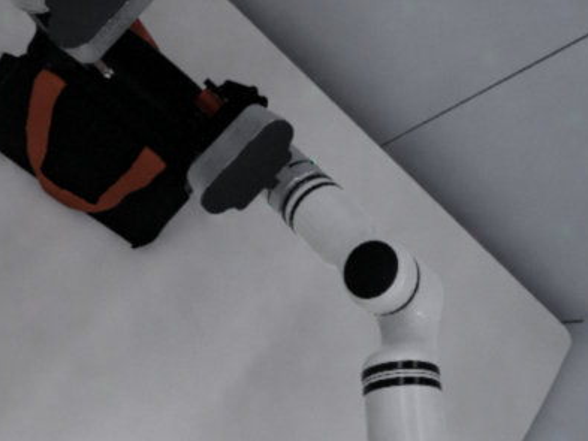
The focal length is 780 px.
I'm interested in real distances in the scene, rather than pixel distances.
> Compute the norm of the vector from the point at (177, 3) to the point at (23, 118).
Estimated: 0.290 m.
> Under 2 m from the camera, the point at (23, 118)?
Yes
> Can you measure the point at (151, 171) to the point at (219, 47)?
Straight line: 0.284 m.
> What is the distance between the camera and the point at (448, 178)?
1.134 m from the camera.
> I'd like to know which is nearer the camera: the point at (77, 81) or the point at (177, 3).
The closer one is the point at (77, 81).
